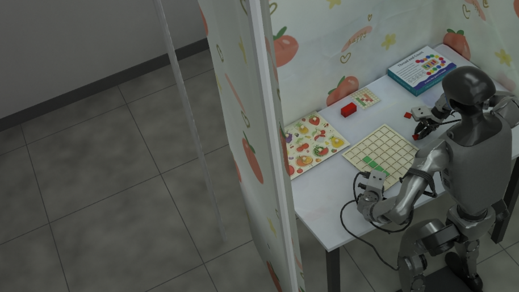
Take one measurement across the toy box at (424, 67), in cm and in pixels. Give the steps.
True size ≈ 21.8 cm
Edges: (399, 84), (443, 56)
Size in pixels = √((443 − 399)² + (84 − 56)²) = 52 px
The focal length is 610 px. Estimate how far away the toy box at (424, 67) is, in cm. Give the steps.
Distance = focal length × true size / size in pixels = 610 × 21.8 / 52 = 255.7 cm
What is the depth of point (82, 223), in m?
3.01
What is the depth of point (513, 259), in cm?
263.3
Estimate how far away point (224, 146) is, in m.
3.25
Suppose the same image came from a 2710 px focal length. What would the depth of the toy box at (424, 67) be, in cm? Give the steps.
Distance = focal length × true size / size in pixels = 2710 × 21.8 / 52 = 1136.1 cm
